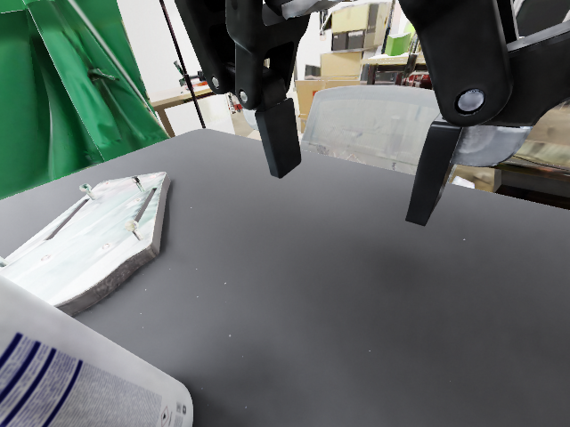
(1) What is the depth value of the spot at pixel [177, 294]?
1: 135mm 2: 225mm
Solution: 2
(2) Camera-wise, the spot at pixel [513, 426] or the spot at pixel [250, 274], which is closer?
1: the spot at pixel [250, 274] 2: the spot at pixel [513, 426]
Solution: 2
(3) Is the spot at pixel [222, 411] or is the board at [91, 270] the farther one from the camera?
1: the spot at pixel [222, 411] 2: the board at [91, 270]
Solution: 2
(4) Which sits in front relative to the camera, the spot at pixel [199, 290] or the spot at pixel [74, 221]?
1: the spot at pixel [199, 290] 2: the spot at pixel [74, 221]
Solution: 1
